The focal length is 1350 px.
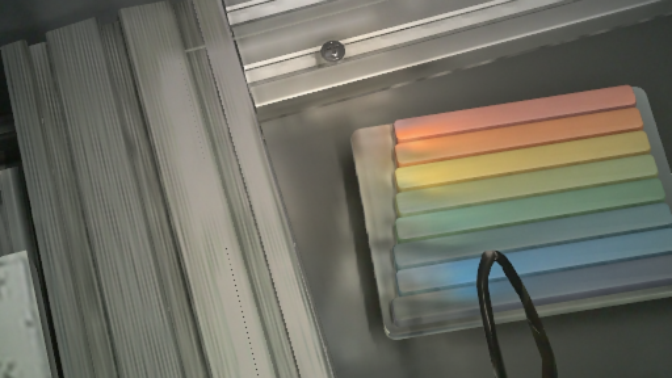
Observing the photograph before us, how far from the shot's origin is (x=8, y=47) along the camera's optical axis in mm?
537

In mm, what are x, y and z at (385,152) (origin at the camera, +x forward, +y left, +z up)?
(498, -18, 13)

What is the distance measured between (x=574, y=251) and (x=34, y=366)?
0.625 ft

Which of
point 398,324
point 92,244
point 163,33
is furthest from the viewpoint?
point 163,33

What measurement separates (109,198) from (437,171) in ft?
0.397

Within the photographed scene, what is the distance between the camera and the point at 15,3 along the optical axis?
51.5 centimetres

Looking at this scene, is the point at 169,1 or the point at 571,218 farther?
the point at 169,1

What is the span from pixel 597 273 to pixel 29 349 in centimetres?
19.8

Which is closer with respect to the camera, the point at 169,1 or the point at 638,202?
the point at 638,202

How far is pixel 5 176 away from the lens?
0.526m

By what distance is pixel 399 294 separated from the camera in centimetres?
46.6

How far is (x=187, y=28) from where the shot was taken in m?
0.543

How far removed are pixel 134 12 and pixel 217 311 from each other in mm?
137

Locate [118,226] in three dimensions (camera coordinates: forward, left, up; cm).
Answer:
(49.3, 7.9, -1.4)

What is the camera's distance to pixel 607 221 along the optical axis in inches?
18.61

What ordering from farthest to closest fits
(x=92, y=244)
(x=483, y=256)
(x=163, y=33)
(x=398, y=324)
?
(x=163, y=33), (x=92, y=244), (x=398, y=324), (x=483, y=256)

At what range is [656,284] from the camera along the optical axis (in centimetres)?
46.3

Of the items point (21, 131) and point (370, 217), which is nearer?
point (370, 217)

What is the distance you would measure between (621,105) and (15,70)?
0.234m

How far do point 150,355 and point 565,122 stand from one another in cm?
17.1

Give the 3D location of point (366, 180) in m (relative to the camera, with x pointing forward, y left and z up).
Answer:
(0.493, -0.011, 0.003)

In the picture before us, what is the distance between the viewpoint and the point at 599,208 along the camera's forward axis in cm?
47.6

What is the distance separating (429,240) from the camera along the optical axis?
1.551ft
